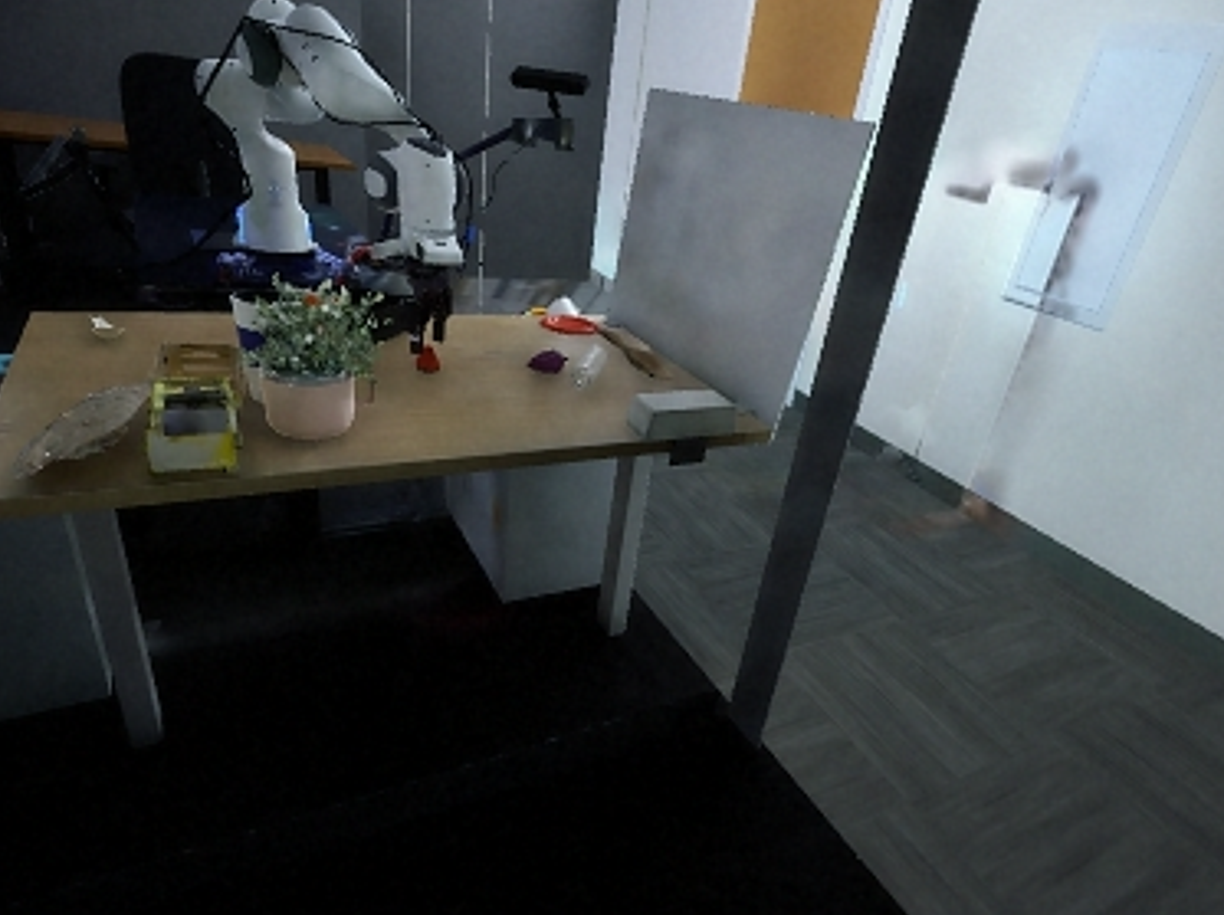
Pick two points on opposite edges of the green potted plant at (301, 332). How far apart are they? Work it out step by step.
True size ≈ 16.9 cm
Opposite edges: (252, 323), (378, 347)
Size in pixels = √((378 - 252)² + (347 - 323)²) = 128 px
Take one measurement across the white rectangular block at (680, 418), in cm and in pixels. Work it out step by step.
True size ≈ 13.4 cm
Opposite edges: (680, 390), (680, 465)
Size in pixels = 465 - 390 = 75 px
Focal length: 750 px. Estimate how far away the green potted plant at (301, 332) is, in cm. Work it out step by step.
Depth = focal length · true size / size in pixels = 750 · 16.9 / 128 = 99.0 cm
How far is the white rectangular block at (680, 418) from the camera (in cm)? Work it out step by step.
Depth = focal length · true size / size in pixels = 750 · 13.4 / 75 = 134.0 cm
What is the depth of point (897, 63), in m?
1.134
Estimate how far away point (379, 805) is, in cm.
133.1
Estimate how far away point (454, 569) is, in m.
2.114
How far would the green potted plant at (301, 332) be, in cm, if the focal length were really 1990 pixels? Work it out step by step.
Depth = focal length · true size / size in pixels = 1990 · 16.9 / 128 = 262.7 cm
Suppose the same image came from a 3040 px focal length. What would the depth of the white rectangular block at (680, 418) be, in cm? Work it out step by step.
Depth = focal length · true size / size in pixels = 3040 · 13.4 / 75 = 543.1 cm
